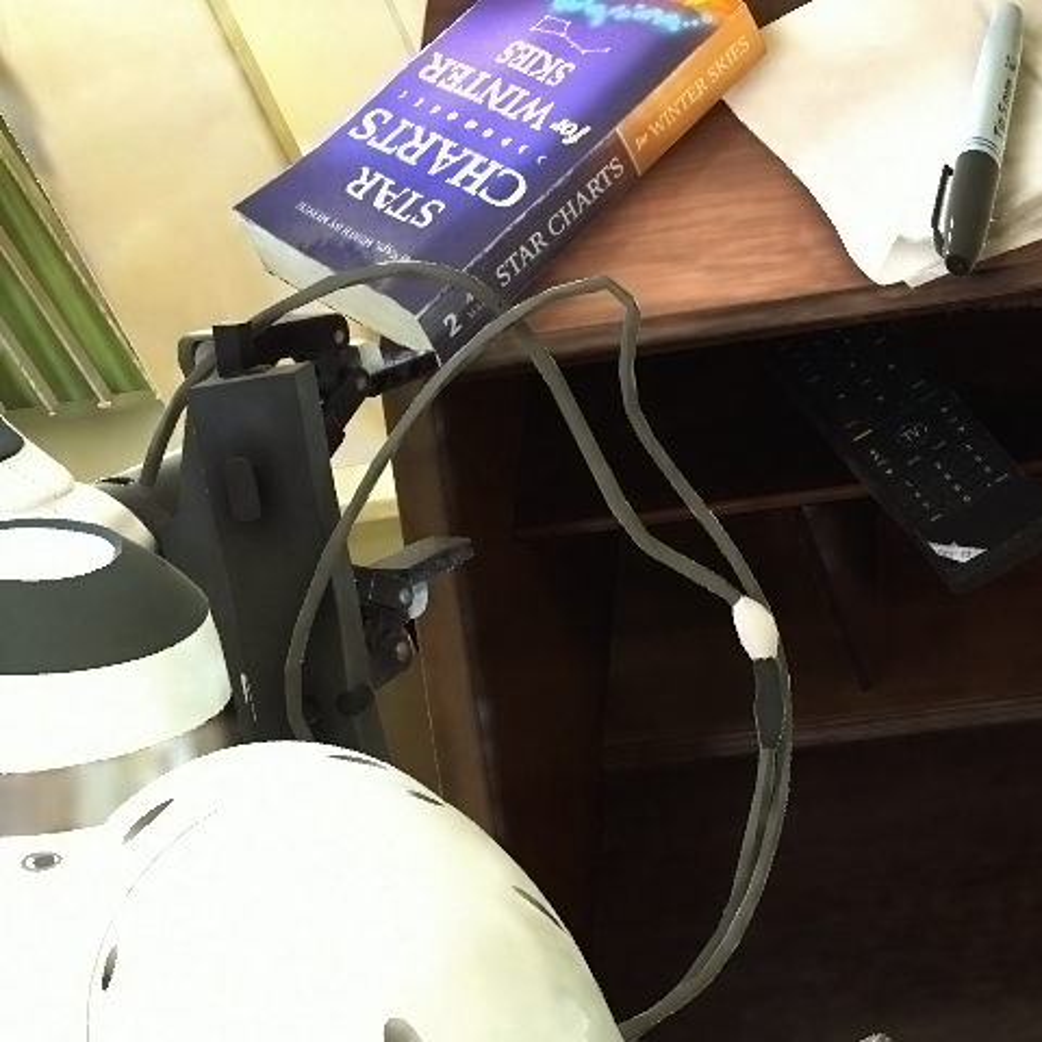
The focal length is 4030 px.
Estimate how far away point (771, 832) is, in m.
1.253
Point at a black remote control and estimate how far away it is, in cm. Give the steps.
Location: (912, 411)
Edge pixels: (860, 481), (959, 398)
Span in pixels = √((959 - 860)² + (481 - 398)²) = 129 px
Real span ≈ 5.1 cm
Distance from the camera = focal length × real span / span in pixels = 4030 × 5.1 / 129 = 159.3 cm
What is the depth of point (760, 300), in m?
1.523
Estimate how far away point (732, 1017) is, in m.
1.630
